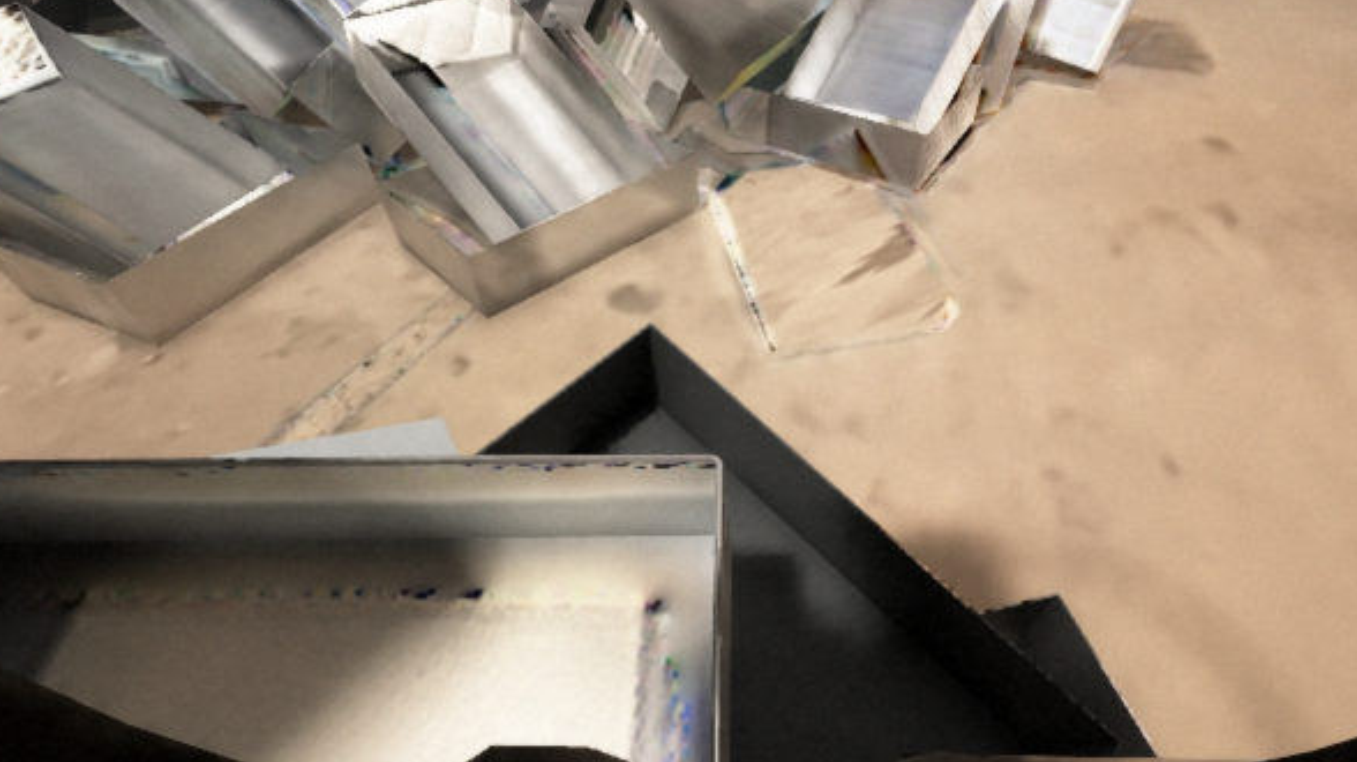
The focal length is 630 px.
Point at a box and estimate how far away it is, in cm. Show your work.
Location: (476, 137)
Edge pixels: (424, 159), (558, 48)
Size in pixels = √((558 − 424)² + (159 − 48)²) = 174 px
Real size ≈ 13.9 cm
Distance = focal length × real size / size in pixels = 630 × 13.9 / 174 = 50.3 cm
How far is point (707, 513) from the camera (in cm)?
15.4
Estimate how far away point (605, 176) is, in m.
0.53
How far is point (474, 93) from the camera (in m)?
0.52
